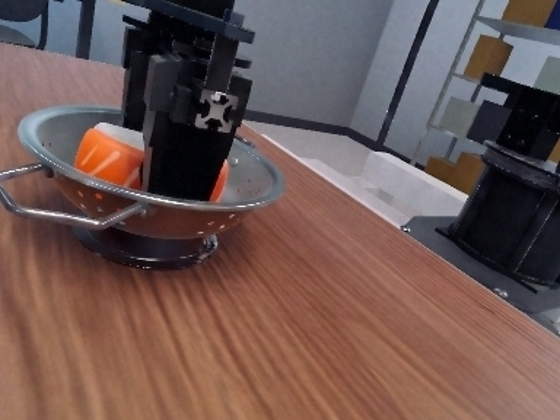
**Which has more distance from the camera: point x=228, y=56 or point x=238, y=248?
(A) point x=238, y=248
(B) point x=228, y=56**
(A)

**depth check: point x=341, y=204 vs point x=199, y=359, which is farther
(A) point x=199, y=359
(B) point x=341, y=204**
(B)

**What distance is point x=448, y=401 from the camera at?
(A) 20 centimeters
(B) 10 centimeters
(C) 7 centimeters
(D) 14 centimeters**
(D)

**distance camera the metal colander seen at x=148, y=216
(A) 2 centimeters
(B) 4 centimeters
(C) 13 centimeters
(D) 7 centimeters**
(C)

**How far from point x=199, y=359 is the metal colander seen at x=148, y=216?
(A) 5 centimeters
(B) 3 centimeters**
(A)

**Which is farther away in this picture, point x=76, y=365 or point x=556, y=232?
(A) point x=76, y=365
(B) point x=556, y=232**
(B)

